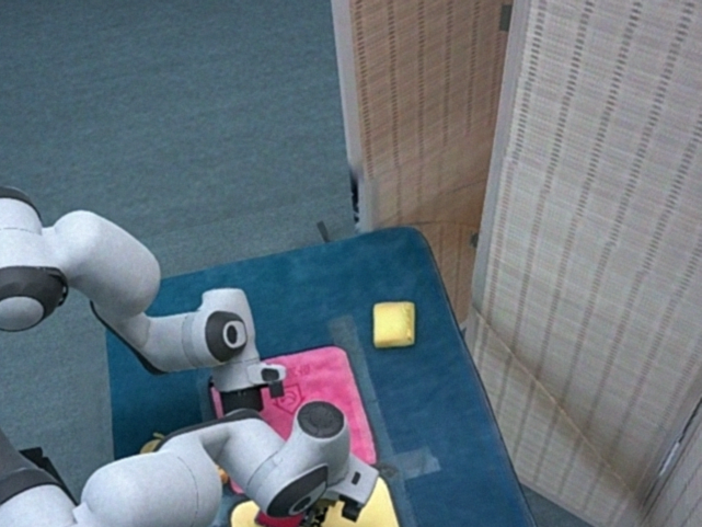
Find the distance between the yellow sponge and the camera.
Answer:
around 1.7 m
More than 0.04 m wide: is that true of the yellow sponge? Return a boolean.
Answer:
true
